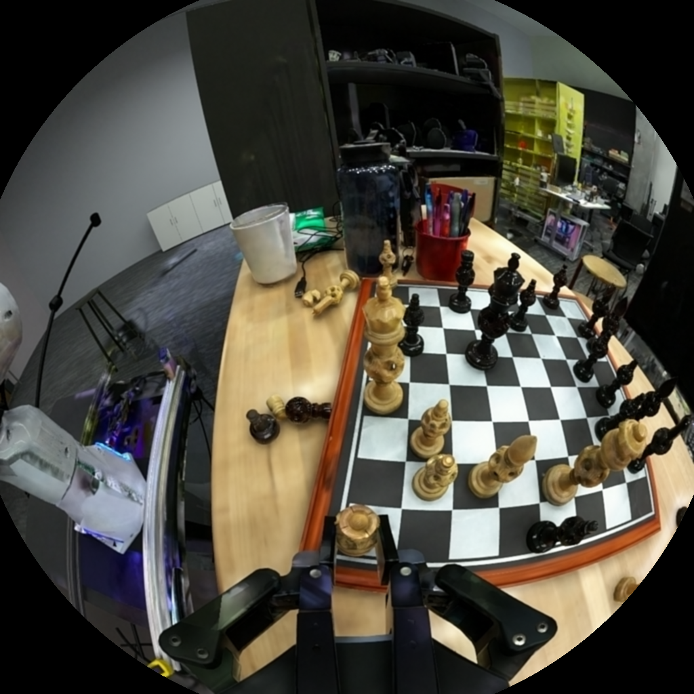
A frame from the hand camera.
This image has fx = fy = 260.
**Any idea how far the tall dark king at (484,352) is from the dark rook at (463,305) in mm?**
About 83 millimetres.

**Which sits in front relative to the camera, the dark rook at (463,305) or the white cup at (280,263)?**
The dark rook.

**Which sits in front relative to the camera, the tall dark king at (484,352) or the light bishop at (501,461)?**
The light bishop.

